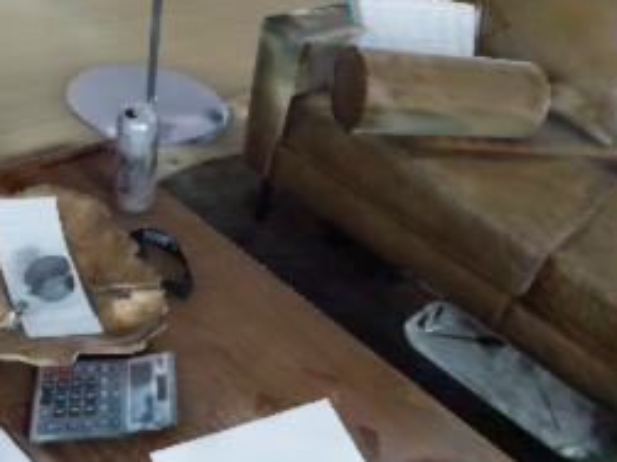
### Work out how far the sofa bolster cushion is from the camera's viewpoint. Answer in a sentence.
The camera is 136.5 cm from the sofa bolster cushion.

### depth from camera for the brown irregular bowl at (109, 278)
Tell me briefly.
Looks like 82.0 cm.

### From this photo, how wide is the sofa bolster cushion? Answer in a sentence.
My estimate is 16.0 cm.

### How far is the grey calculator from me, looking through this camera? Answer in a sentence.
I'd estimate 69.3 cm.

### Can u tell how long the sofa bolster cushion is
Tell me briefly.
48.5 cm, roughly.

